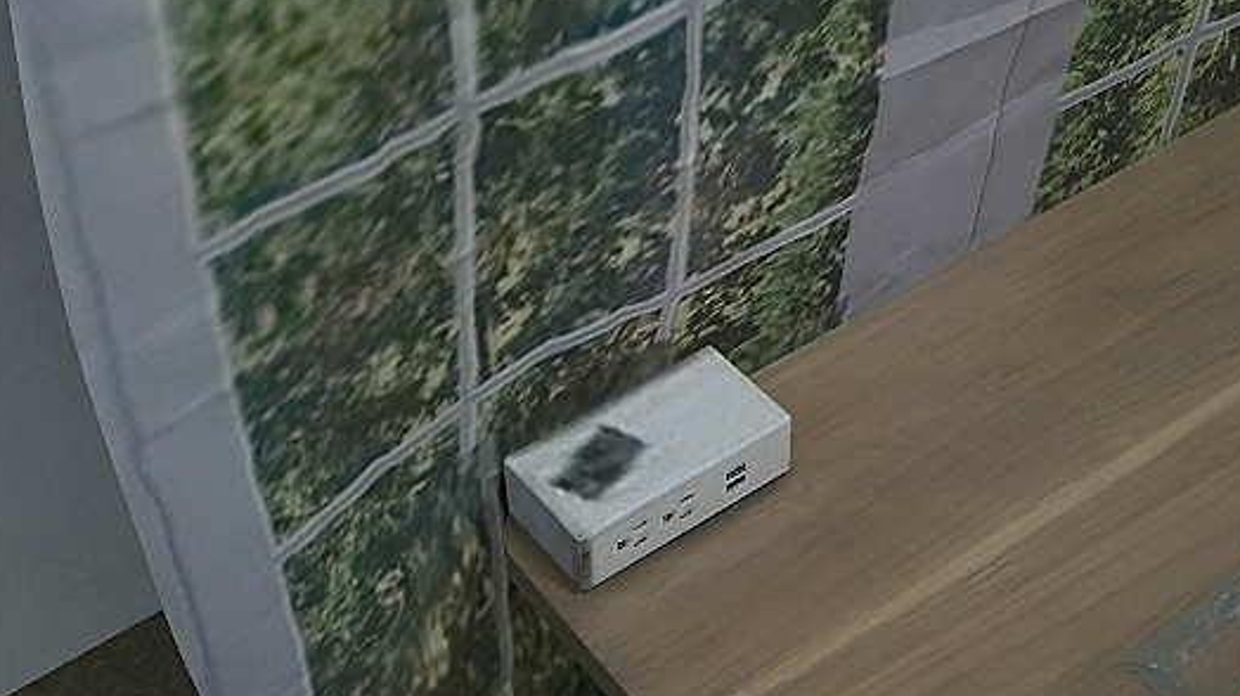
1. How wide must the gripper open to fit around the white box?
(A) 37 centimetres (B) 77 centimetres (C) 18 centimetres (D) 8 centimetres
D
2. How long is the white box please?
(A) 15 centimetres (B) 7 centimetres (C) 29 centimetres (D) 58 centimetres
A
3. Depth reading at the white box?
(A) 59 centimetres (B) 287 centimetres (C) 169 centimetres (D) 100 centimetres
D
